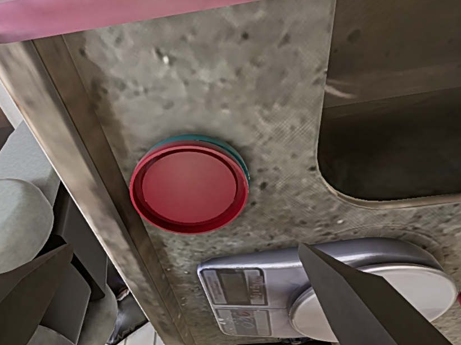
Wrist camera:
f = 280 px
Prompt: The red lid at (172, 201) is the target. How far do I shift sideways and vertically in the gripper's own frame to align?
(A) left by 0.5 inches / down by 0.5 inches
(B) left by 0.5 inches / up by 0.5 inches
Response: A

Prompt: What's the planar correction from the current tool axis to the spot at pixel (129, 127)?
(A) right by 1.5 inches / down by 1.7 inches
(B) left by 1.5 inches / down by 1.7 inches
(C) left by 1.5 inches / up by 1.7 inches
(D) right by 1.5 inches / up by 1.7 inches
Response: C

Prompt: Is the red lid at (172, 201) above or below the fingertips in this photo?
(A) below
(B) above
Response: B

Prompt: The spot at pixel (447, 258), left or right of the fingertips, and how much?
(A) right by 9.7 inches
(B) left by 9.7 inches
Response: A

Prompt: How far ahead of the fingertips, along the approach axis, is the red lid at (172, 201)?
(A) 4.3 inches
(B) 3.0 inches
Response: B

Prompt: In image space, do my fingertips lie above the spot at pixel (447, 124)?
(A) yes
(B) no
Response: B

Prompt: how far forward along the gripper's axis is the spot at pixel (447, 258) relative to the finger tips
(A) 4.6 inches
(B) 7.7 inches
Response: A

